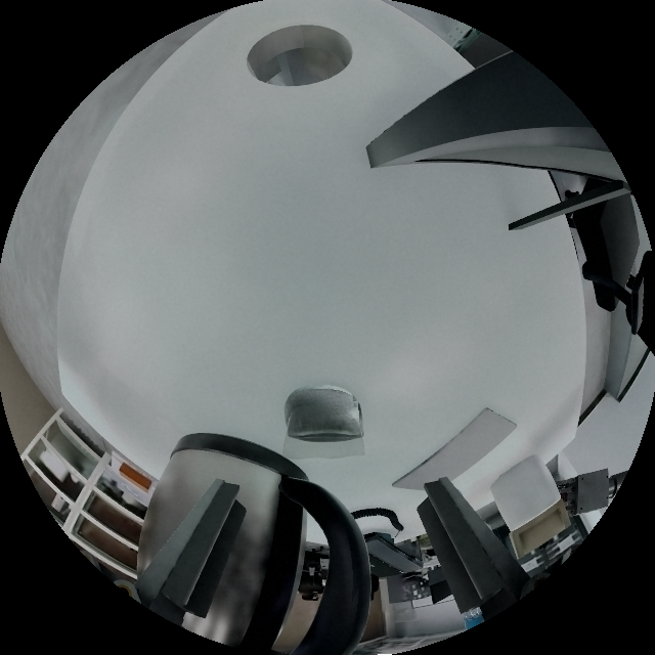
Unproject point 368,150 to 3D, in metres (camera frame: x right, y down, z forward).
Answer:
(0.020, -0.086, 0.088)

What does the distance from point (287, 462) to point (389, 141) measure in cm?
23.1

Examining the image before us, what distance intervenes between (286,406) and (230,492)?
0.081m

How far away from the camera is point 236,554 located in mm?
89

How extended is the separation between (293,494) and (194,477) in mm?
78

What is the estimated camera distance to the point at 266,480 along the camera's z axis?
15.3 centimetres

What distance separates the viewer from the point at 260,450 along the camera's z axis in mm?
173

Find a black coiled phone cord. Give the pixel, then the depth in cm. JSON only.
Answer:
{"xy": [399, 527], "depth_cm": 28.8}

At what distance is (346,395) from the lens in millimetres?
148

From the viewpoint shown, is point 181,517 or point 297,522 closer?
point 181,517

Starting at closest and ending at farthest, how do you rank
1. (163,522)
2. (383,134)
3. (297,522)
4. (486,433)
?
(383,134) → (163,522) → (297,522) → (486,433)

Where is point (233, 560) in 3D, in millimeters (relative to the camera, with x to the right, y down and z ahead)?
(-60, 150, 84)

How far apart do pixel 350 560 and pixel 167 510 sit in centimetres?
13.1

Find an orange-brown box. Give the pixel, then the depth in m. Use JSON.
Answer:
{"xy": [135, 478], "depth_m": 0.908}

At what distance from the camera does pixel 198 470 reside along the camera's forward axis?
0.137 metres

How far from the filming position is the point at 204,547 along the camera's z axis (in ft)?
0.139

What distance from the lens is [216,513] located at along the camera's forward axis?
2.35 inches

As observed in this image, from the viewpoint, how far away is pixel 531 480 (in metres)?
0.194

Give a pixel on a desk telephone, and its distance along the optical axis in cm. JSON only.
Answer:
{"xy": [416, 549], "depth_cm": 32.5}

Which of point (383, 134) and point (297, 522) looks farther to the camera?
point (297, 522)
